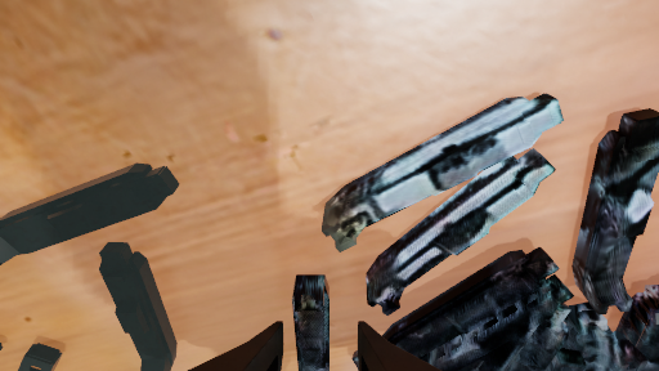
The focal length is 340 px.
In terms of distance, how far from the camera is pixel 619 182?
0.105m

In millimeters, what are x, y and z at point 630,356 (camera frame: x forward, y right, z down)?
(131, 117, 67)

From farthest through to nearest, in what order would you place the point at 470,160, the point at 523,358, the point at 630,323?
the point at 630,323, the point at 523,358, the point at 470,160

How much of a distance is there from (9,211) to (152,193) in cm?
6.0

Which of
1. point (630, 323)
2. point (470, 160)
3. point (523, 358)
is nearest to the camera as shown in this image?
point (470, 160)

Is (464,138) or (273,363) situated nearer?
(464,138)

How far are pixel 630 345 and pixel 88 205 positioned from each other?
0.208m

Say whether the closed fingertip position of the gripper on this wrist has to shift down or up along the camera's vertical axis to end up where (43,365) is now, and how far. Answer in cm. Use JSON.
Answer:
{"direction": "down", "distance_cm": 1.9}

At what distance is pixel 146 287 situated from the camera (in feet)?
0.439

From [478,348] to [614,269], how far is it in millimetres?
58

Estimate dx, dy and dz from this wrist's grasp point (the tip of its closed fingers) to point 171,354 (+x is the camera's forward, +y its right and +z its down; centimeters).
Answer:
(1.1, -7.0, 1.4)

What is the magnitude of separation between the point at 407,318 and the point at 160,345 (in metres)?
0.110

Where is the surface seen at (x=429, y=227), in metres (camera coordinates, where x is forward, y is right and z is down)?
(0.118, 0.035, 0.015)

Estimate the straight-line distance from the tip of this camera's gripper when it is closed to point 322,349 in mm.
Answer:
10

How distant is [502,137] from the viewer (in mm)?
97

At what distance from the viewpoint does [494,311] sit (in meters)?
0.124

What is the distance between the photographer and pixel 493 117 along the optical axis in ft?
0.315

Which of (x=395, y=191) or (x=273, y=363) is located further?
(x=273, y=363)

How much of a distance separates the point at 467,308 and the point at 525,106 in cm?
7.5

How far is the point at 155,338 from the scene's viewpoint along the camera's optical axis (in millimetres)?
147

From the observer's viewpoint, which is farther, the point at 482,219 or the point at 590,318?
the point at 590,318

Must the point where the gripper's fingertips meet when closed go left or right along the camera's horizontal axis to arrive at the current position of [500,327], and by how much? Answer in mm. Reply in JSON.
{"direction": "right", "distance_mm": 66}

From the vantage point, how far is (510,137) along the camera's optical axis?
9.7 cm

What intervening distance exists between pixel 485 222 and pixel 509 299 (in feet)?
0.117

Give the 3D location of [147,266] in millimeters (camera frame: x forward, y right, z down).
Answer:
(134, -73, 32)

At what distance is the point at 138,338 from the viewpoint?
14.7 centimetres

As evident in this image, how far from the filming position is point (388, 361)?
0.095 meters
